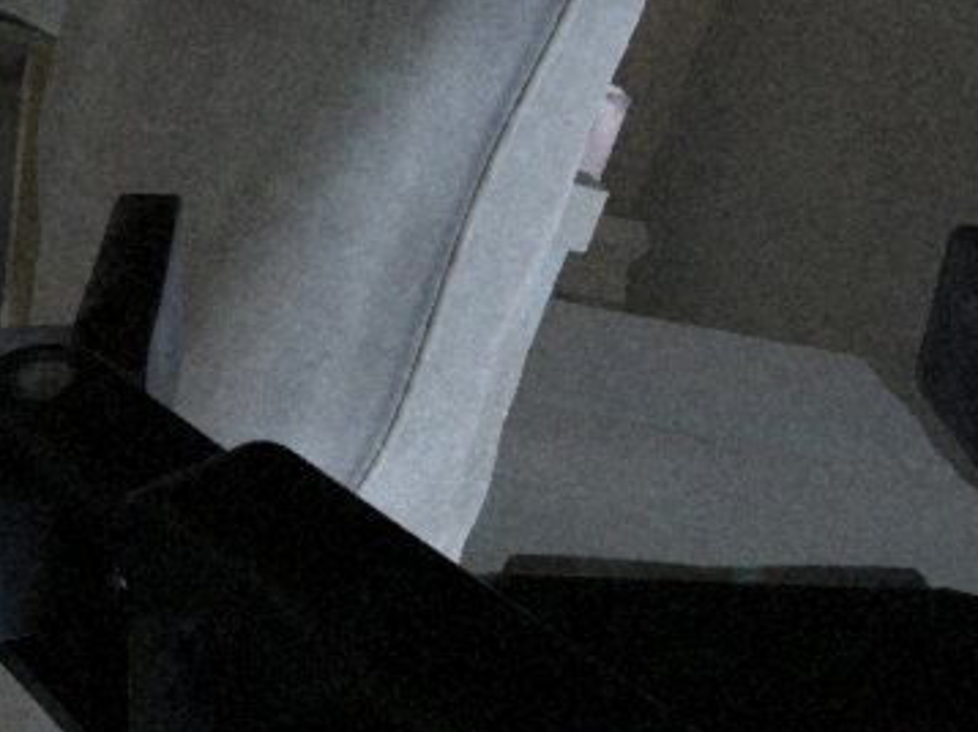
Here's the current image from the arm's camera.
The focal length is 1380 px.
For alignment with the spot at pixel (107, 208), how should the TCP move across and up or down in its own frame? left: 6.4 centimeters and down: 2.9 centimeters
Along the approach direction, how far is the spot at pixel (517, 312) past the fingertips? 9.1 centimeters
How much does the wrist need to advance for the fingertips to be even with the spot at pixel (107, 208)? 7.4 centimeters
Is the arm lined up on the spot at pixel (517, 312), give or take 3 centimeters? no
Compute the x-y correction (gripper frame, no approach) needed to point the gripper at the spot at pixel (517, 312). right: 1.5 centimeters and down: 6.0 centimeters
